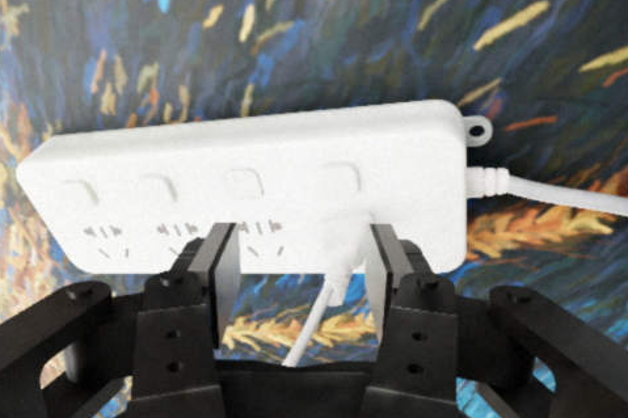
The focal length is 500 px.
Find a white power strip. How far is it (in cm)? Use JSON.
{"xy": [97, 223], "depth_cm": 24.9}
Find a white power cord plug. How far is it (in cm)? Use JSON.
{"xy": [352, 233], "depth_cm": 20.2}
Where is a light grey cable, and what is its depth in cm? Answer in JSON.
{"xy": [327, 292], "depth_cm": 18.0}
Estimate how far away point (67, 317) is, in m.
0.097
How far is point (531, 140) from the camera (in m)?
0.206
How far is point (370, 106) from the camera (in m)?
0.207
